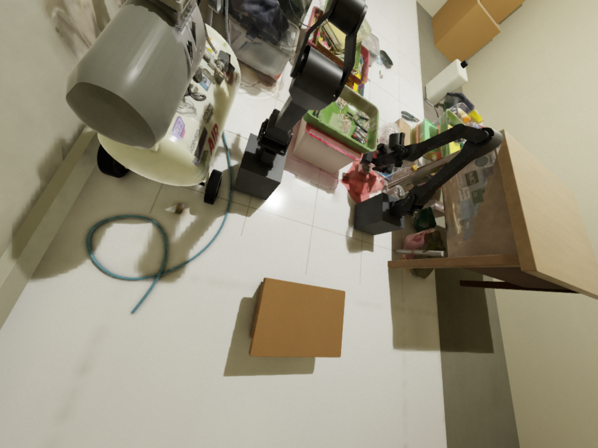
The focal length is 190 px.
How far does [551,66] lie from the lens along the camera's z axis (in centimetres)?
152.2

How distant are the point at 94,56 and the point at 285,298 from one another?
0.634 metres

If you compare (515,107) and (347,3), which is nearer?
(347,3)

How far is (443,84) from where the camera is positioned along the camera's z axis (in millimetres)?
1562

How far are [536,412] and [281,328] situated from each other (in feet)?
5.961

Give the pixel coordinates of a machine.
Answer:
(139, 95)

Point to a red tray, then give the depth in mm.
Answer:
(353,77), 1100 mm

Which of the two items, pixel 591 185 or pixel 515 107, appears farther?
pixel 515 107

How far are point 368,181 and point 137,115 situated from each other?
101.4cm

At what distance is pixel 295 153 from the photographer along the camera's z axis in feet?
2.994

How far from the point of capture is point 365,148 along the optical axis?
80.8cm

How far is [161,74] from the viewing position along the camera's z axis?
11.84 inches

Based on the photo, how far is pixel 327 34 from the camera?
1071mm

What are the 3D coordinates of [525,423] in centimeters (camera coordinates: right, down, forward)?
(141.8, 125.3, 118.6)

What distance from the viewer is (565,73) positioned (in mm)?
1441

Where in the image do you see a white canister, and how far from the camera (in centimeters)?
(448, 80), 153.2 centimeters

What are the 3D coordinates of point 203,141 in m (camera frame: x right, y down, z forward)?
(-0.259, -0.224, 0.513)

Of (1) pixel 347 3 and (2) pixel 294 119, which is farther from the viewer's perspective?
(2) pixel 294 119

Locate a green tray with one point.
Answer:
(359, 104)

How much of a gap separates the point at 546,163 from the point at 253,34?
214.3 cm

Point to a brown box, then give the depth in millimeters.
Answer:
(301, 334), 613 millimeters

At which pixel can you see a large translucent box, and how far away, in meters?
(240, 45), 0.850 meters

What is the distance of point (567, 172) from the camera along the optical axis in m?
1.302
